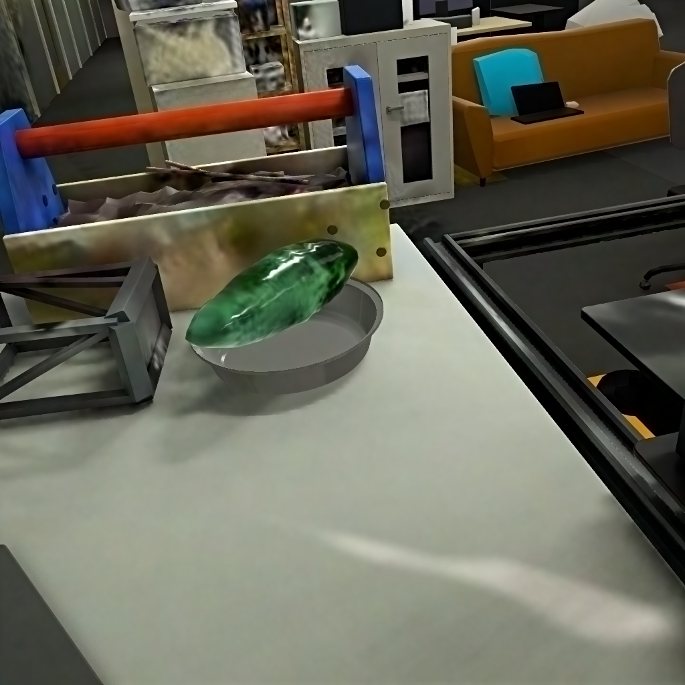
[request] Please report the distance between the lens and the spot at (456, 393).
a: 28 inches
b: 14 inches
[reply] b
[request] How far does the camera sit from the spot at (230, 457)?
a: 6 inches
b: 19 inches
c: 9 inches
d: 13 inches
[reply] d
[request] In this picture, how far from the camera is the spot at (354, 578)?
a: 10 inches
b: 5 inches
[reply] a
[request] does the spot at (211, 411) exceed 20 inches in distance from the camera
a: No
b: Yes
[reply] a
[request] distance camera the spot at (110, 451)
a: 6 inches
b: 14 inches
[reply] b
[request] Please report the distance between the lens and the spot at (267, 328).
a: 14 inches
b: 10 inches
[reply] a
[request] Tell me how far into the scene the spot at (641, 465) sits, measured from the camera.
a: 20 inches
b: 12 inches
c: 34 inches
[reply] b
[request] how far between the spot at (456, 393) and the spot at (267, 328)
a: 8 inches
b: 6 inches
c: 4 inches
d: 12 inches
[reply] c
